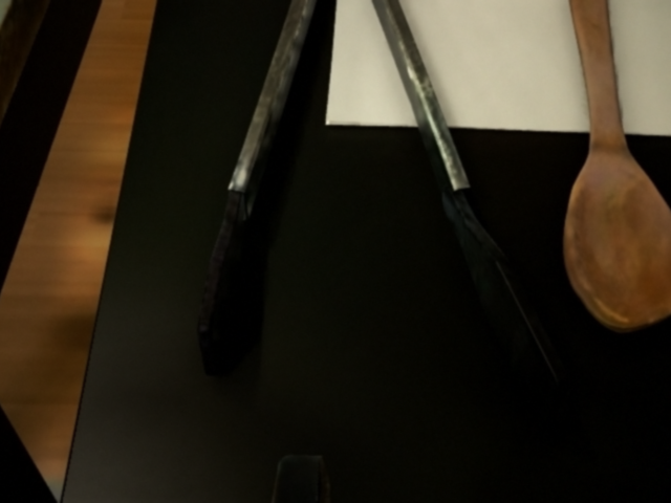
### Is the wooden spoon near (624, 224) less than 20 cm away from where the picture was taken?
nope

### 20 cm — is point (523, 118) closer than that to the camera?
nope

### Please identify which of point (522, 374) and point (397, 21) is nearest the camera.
point (522, 374)

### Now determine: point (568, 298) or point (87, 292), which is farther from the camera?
point (87, 292)

